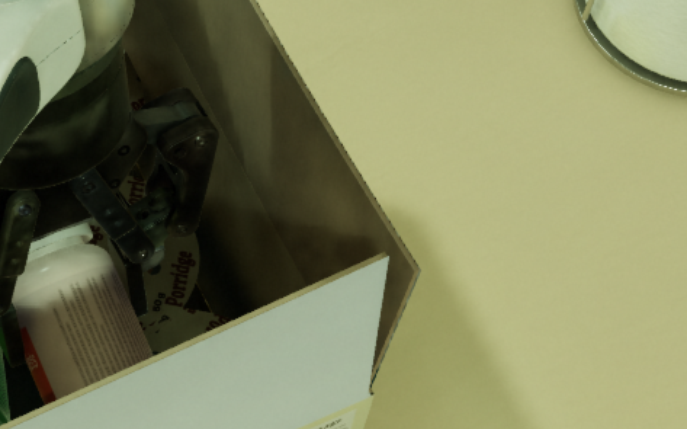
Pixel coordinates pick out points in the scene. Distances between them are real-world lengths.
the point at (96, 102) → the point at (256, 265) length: 18.1 cm.
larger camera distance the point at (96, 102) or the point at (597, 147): The point at (597, 147).
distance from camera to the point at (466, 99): 91.2 cm.
